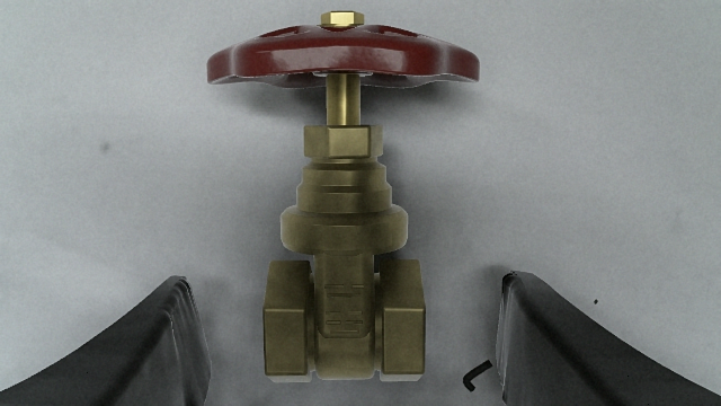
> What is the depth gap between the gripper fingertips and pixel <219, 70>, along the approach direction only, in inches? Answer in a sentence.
The gripper's remaining advance to be level with pixel <219, 70> is 0.2in.
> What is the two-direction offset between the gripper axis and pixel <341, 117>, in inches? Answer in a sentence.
To line the gripper up with pixel <341, 117> in its own frame, it should move 0.1in to the left and 1.6in up.
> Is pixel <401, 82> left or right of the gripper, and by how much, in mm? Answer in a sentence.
I need to move sideways to line up with pixel <401, 82>, and the move is 11mm to the right.
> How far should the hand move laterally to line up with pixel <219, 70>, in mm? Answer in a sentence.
To be in line with pixel <219, 70>, the fingertips should slide 25mm to the left.
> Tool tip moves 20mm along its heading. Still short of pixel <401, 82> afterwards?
yes
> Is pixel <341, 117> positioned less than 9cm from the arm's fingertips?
yes
